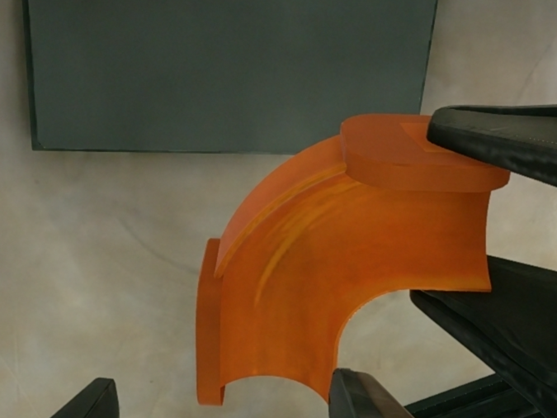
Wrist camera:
In the depth comparison of point (381, 164) and the orange marble run bend at (294, 288), the closer one is point (381, 164).
Between point (337, 319) and point (432, 74), the greater distance from the camera belongs to point (432, 74).
Checking point (246, 401) against point (363, 136), the one with less depth is point (363, 136).
The depth of point (547, 244) is 29.2 cm.
The z-distance from the camera to point (381, 304) is 29.3 cm.
